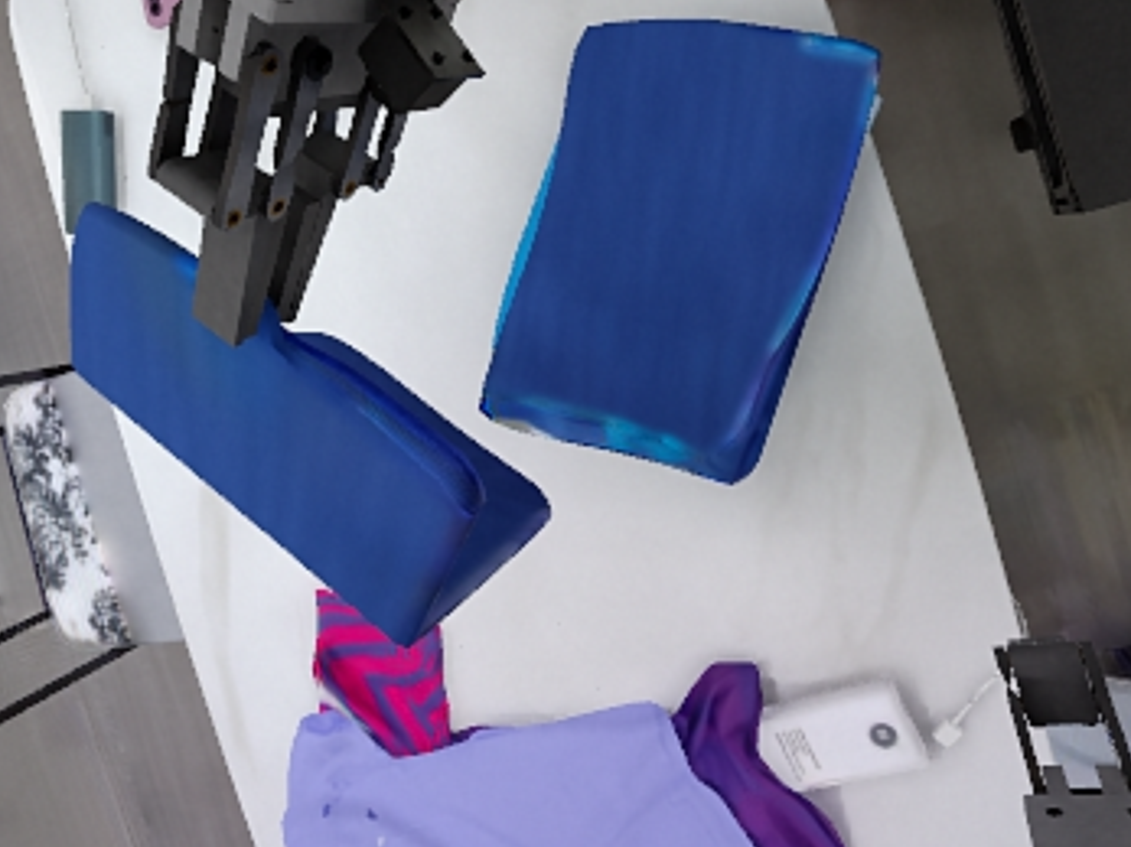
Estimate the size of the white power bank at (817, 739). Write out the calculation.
Physical span: about 12.7 cm
Edges: (759, 751), (912, 721)
Apparent span = sqrt((912 - 759)^2 + (751 - 721)^2) = 156 px
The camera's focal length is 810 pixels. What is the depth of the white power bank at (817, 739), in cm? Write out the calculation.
Distance = focal length * physical span / apparent span = 810 * 12.7 / 156 = 65.9 cm
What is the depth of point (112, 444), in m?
1.374
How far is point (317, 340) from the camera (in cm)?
59.2
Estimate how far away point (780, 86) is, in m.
0.617
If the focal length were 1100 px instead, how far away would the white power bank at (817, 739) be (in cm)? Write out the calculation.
Distance = focal length * physical span / apparent span = 1100 * 12.7 / 156 = 89.6 cm
